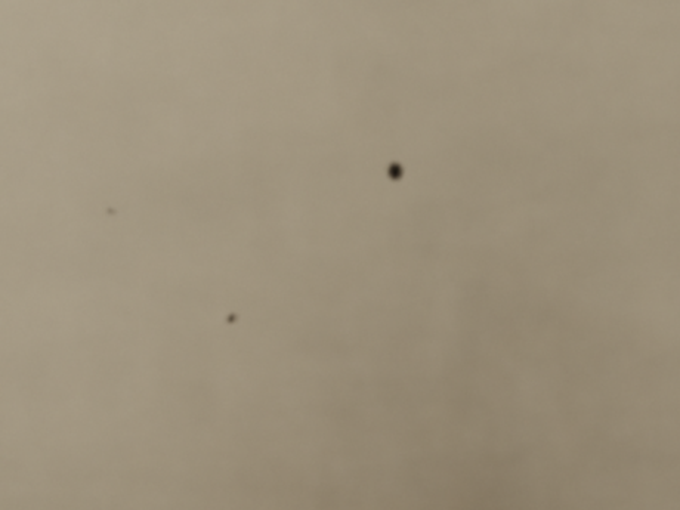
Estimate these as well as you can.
(1) Depth of the point at (597, 135) from the viewer in cm? Just the number.
Solution: 16.9
(2) What is the distance between the camera and the point at (562, 175) in cm? Just the number.
Solution: 17.0
(3) What's the camera depth reading for the point at (333, 241) in cm? Just the number.
Solution: 16.8
(4) If I'm looking through this camera, how far away is the point at (166, 108) in cm? Just the number.
Solution: 15.9
(5) Range to the point at (624, 117) in cm? Just the number.
Solution: 16.9
